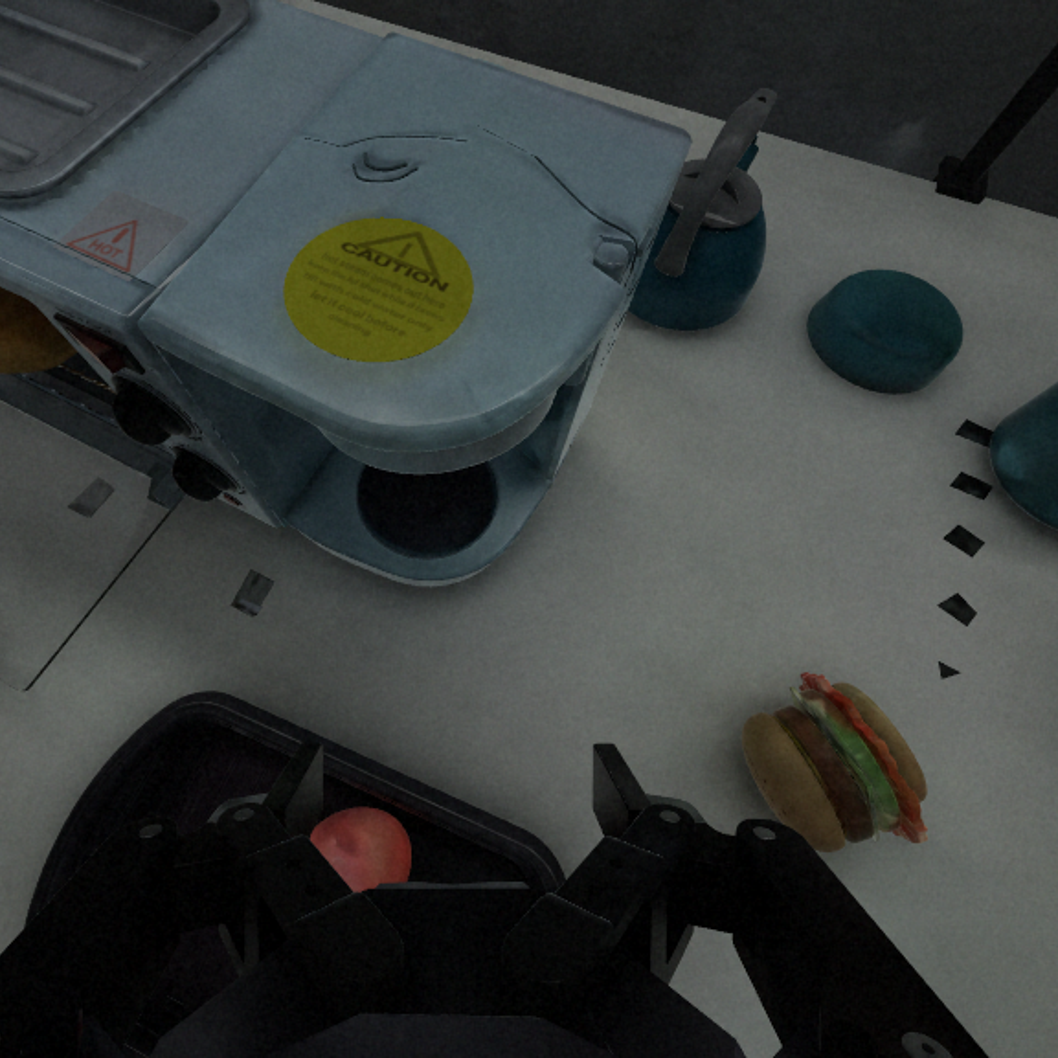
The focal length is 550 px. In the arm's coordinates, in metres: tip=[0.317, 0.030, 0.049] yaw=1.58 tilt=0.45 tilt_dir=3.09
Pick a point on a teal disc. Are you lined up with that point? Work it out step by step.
Teal disc: pixel (891, 355)
Going straight down, the gripper lands at: (452, 759)
Error right in the picture: about 0.321 m
Error up in the picture: about 0.272 m
Picture right, in the arm's axes = (cos(yaw), sin(yaw)) = (cos(1.58), sin(1.58)) = (-0.009, 1.000)
Picture up, in the arm's axes = (-sin(yaw), cos(yaw)) = (-1.000, -0.009)
Move = error right * picture right + error up * picture up = 0.321 * (-0.009, 1.000) + 0.272 * (-1.000, -0.009) = (-0.275, 0.319) m
Target = tip + move = (0.317, 0.030) + (-0.275, 0.319) = (0.042, 0.349) m
Length of the move = sqrt((-0.275)^2 + 0.319^2) = 0.421 m
Lined up (within 0.02 m)? 0.421 >= 0.02, so no
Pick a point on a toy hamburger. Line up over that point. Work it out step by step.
Toy hamburger: pixel (836, 770)
Going straight down, the gripper lands at: (452, 759)
Error right in the picture: about 0.178 m
Error up in the picture: about -0.006 m
Picture right, in the arm's axes = (cos(yaw), sin(yaw)) = (cos(1.58), sin(1.58)) = (-0.009, 1.000)
Picture up, in the arm's axes = (-sin(yaw), cos(yaw)) = (-1.000, -0.009)
Move = error right * picture right + error up * picture up = 0.178 * (-0.009, 1.000) + (-0.006) * (-1.000, -0.009) = (0.004, 0.178) m
Target = tip + move = (0.317, 0.030) + (0.004, 0.178) = (0.321, 0.208) m
Length of the move = sqrt(0.004^2 + 0.178^2) = 0.178 m
Lined up before moving (within 0.02 m)? 0.178 >= 0.02, so no
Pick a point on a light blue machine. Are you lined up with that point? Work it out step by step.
Light blue machine: pixel (210, 263)
Going straight down, the gripper lands at: (452, 759)
Error right in the picture: about -0.083 m
Error up in the picture: about 0.151 m
Picture right, in the arm's axes = (cos(yaw), sin(yaw)) = (cos(1.58), sin(1.58)) = (-0.009, 1.000)
Picture up, in the arm's axes = (-sin(yaw), cos(yaw)) = (-1.000, -0.009)
Move = error right * picture right + error up * picture up = -0.083 * (-0.009, 1.000) + 0.151 * (-1.000, -0.009) = (-0.150, -0.084) m
Target = tip + move = (0.317, 0.030) + (-0.150, -0.084) = (0.167, -0.054) m
Length of the move = sqrt((-0.150)^2 + (-0.084)^2) = 0.172 m
Lined up (within 0.02 m)? 0.172 >= 0.02, so no
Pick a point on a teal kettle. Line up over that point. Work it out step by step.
Teal kettle: pixel (695, 287)
Going straight down, the gripper lands at: (452, 759)
Error right in the picture: about 0.179 m
Error up in the picture: about 0.321 m
Picture right, in the arm's axes = (cos(yaw), sin(yaw)) = (cos(1.58), sin(1.58)) = (-0.009, 1.000)
Picture up, in the arm's axes = (-sin(yaw), cos(yaw)) = (-1.000, -0.009)
Move = error right * picture right + error up * picture up = 0.179 * (-0.009, 1.000) + 0.321 * (-1.000, -0.009) = (-0.323, 0.176) m
Target = tip + move = (0.317, 0.030) + (-0.323, 0.176) = (-0.006, 0.206) m
Length of the move = sqrt((-0.323)^2 + 0.176^2) = 0.368 m
Lined up before moving (within 0.02 m)? 0.368 >= 0.02, so no
